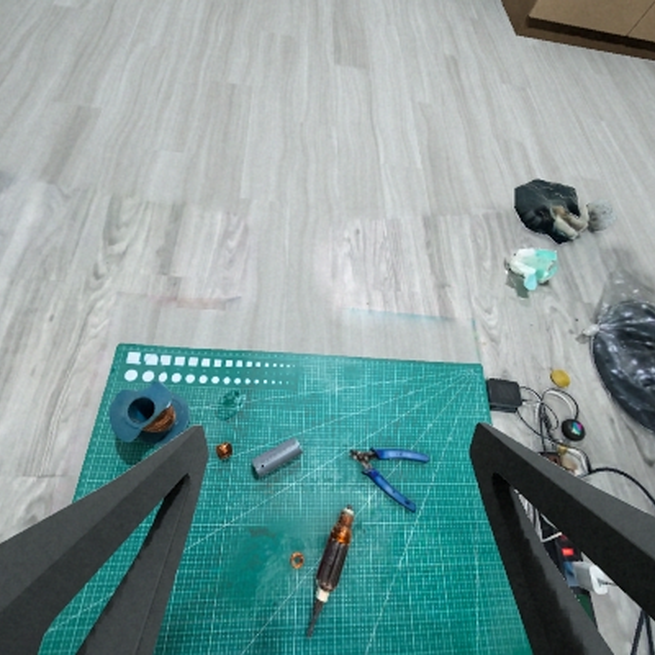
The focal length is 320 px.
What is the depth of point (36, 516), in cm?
60.1
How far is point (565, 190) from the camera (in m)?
1.173
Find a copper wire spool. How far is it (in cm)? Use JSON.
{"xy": [176, 410], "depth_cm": 46.8}
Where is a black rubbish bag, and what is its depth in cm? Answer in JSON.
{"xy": [541, 192], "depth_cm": 114.1}
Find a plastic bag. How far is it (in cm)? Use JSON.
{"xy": [631, 325], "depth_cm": 92.8}
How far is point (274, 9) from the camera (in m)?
1.413
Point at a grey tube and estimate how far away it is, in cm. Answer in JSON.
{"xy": [271, 456], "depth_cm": 44.2}
